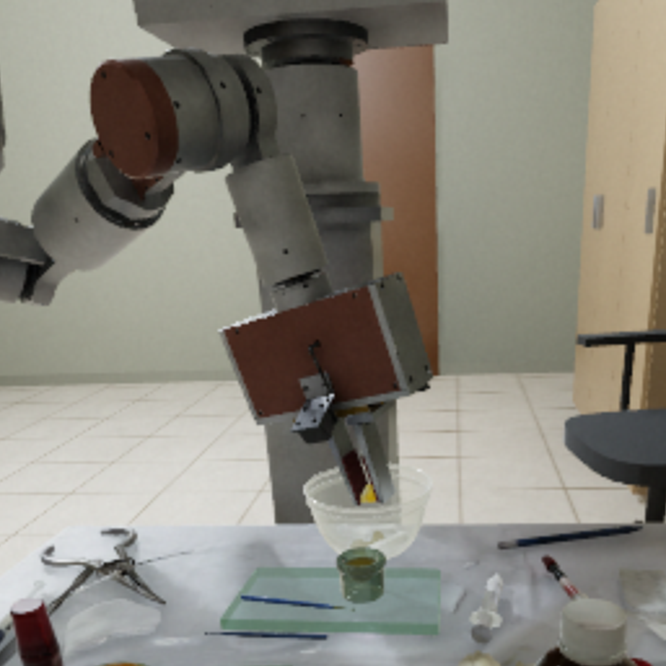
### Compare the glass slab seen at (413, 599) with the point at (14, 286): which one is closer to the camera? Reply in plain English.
Closer: the glass slab seen at (413, 599)

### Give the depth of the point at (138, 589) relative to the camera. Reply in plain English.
That's 20.6 inches.

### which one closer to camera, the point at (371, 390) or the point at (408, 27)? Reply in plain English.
The nearer one is the point at (371, 390).

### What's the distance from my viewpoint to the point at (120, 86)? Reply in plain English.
The depth is 18.6 inches.

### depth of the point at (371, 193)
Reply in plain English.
Estimated at 30.7 inches.

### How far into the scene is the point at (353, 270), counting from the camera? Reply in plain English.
Around 29.8 inches.

